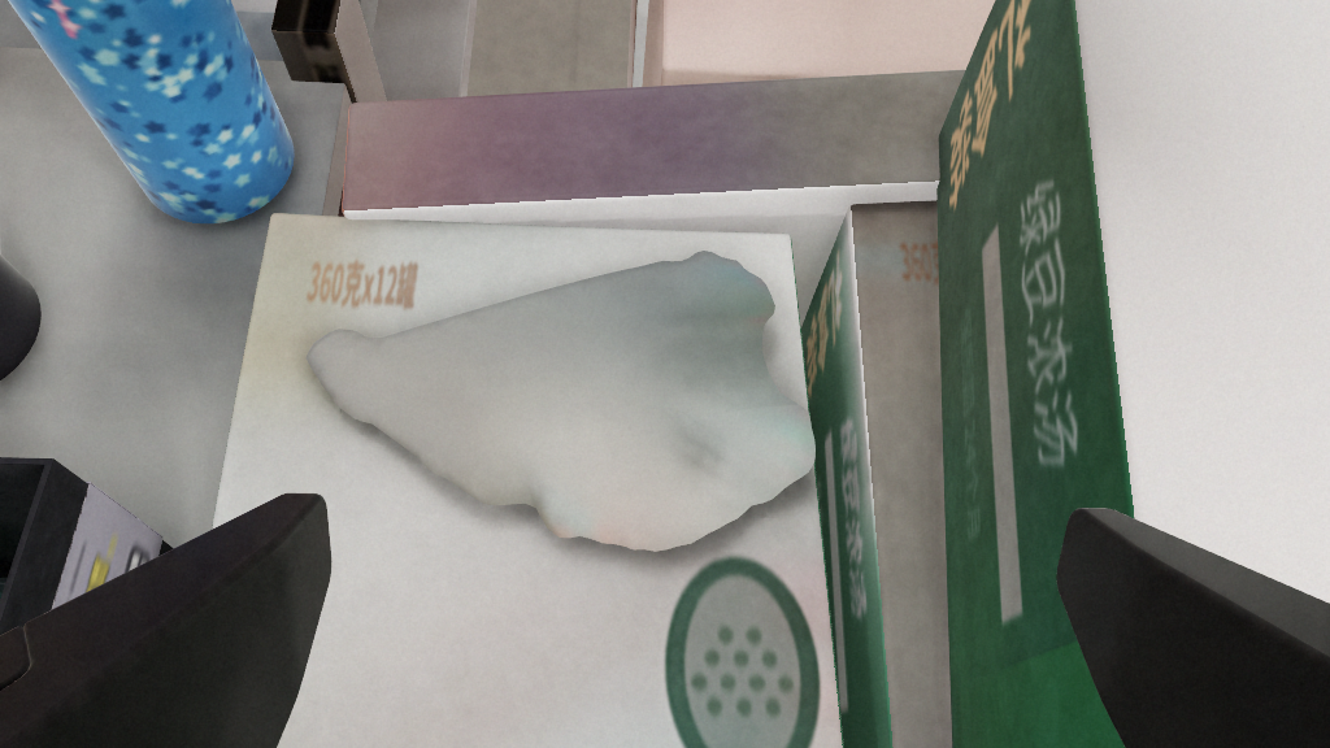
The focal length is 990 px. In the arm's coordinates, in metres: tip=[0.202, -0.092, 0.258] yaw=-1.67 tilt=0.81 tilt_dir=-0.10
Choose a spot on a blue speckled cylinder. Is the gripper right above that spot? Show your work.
Blue speckled cylinder: at (203, 144)
Going straight down, the gripper lands at: (632, 718)
Offset right in the picture ≈ -0.166 m
Offset up in the picture ≈ 0.205 m
Picture right, in the arm's axes = (cos(yaw), sin(yaw)) = (cos(-1.67), sin(-1.67)) = (-0.099, -0.995)
Picture up, in the arm's axes = (-sin(yaw), cos(yaw)) = (0.995, -0.099)
Move = offset right × picture right + offset up × picture up = -0.166 × (-0.099, -0.995) + 0.205 × (0.995, -0.099) = (0.220, 0.145) m
Target = tip + move = (0.202, -0.092) + (0.220, 0.145) = (0.422, 0.053) m
Distance to move = √(0.220² + 0.145²) = 0.263 m
Lined up (within 0.02 m)? 0.263 ≥ 0.02, so no
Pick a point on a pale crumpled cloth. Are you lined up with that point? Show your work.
Pale crumpled cloth: at (663, 352)
Going straight down, the gripper lands at: (632, 718)
Offset right in the picture ≈ 0.007 m
Offset up in the picture ≈ 0.110 m
Picture right, in the arm's axes = (cos(yaw), sin(yaw)) = (cos(-1.67), sin(-1.67)) = (-0.099, -0.995)
Picture up, in the arm's axes = (-sin(yaw), cos(yaw)) = (0.995, -0.099)
Move = offset right × picture right + offset up × picture up = 0.007 × (-0.099, -0.995) + 0.110 × (0.995, -0.099) = (0.109, -0.018) m
Target = tip + move = (0.202, -0.092) + (0.109, -0.018) = (0.311, -0.110) m
Distance to move = √(0.109² + (-0.018)²) = 0.110 m
Lined up (within 0.02 m)? 0.110 ≥ 0.02, so no
